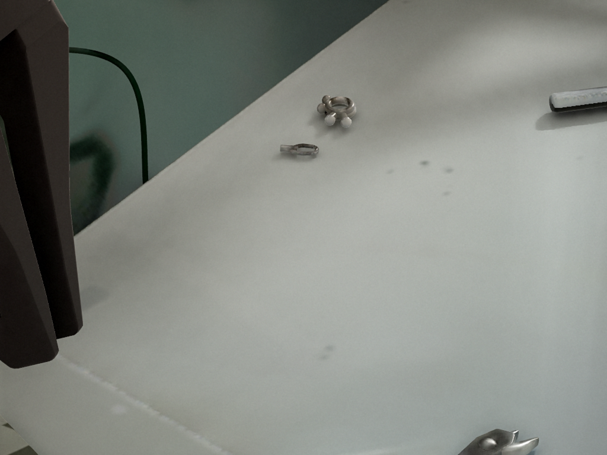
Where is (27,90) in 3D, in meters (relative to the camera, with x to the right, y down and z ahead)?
(-0.062, -0.031, 0.427)

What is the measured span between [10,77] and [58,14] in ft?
0.063

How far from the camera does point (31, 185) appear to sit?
17.31 inches

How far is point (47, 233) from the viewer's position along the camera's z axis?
0.445 m

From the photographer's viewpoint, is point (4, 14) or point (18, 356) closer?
point (4, 14)

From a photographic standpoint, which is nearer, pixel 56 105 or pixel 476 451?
pixel 56 105

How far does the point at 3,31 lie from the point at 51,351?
7.8 cm

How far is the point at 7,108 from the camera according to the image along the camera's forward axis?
1.418 feet

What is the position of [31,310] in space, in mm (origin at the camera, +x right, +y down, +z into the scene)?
(-63, 19, 438)

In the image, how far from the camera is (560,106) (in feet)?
2.069

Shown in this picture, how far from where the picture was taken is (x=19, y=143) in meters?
0.435

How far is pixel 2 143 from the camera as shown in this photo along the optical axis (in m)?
0.418

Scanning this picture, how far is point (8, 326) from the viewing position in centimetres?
44.4

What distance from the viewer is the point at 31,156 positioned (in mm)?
436

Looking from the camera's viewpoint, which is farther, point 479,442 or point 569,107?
point 569,107

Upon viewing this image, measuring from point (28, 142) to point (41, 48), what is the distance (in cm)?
2.2

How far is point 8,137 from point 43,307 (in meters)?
0.040

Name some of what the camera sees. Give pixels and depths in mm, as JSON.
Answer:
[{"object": "small screwdriver", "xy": [558, 106], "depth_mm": 630}, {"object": "small clasp", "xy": [293, 151], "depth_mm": 616}, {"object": "silver grey jewellery", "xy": [349, 104], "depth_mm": 635}]
